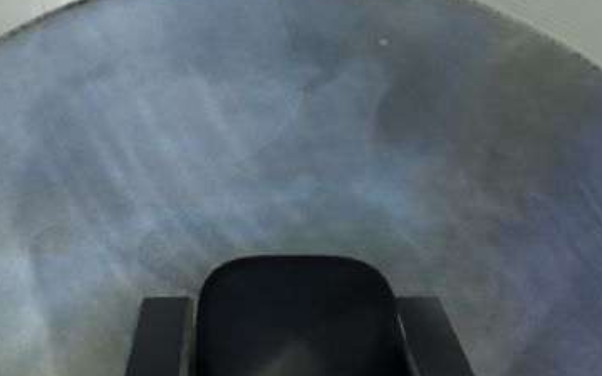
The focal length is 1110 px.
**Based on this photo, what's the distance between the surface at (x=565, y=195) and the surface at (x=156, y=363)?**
7.4 cm

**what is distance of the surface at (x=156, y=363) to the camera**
11.1 cm

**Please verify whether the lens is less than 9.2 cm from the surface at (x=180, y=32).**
nope

